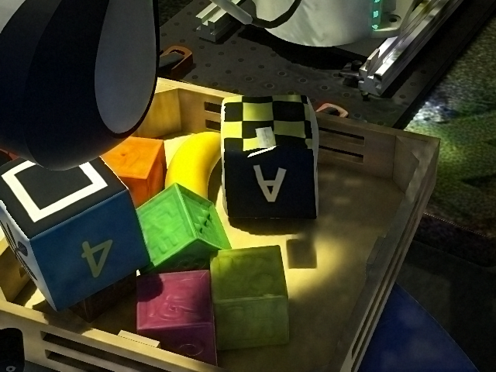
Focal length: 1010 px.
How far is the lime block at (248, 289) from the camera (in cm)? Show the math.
Real size ≈ 7.3 cm
Edge pixels: (245, 248), (254, 347)
Size in pixels = sqrt((254 - 245)^2 + (347 - 248)^2) = 99 px
Depth = focal length * real size / size in pixels = 1010 * 7.3 / 99 = 74.5 cm
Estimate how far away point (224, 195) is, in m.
0.829
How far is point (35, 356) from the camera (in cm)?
73.7
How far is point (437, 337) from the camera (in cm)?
75.1
